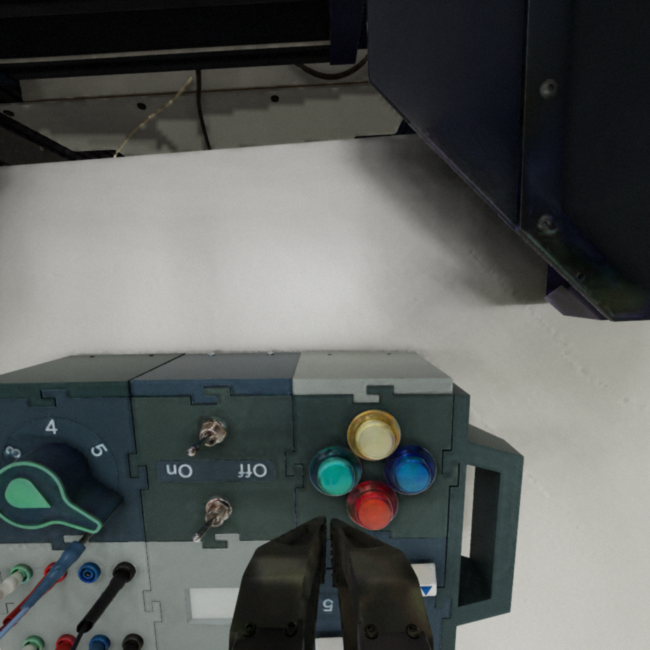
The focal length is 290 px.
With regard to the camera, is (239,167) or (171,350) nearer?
(239,167)

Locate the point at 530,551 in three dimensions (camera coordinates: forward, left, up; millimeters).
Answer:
(289, -201, -222)

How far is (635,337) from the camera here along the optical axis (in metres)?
0.26

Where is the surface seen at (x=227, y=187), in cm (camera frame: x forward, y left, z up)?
(24.2, 8.0, 11.3)

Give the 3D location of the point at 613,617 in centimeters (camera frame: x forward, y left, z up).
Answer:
(29.9, -29.3, -29.7)

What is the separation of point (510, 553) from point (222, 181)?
345 millimetres

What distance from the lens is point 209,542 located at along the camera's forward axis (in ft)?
0.64

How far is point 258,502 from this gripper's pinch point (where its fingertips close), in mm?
58

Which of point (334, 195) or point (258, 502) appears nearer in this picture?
point (258, 502)

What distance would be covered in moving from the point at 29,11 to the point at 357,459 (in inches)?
13.23

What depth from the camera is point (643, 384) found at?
10.48 inches

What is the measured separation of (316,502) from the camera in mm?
192

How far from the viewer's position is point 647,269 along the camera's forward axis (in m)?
0.13

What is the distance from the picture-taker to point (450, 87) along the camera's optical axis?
0.448ft

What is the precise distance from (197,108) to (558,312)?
41.2cm

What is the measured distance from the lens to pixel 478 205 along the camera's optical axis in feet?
0.80

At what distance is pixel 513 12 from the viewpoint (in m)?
0.13

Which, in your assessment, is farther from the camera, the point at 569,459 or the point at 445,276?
the point at 569,459

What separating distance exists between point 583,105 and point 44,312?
38.6cm

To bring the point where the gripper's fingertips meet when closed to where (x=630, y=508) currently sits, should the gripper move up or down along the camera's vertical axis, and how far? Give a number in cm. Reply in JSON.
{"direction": "down", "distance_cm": 6.7}

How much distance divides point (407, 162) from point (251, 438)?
240mm

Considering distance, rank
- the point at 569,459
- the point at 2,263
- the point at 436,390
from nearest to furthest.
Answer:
the point at 436,390 < the point at 2,263 < the point at 569,459

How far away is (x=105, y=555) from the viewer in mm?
197

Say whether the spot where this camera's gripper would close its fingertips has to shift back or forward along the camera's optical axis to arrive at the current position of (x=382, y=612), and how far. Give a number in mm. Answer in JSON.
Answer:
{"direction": "back", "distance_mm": 70}

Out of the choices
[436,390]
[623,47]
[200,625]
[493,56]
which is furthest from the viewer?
[200,625]

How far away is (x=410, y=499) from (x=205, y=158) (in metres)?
0.30

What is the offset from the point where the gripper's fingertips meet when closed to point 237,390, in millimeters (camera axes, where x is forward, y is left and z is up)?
(26, 56, 69)
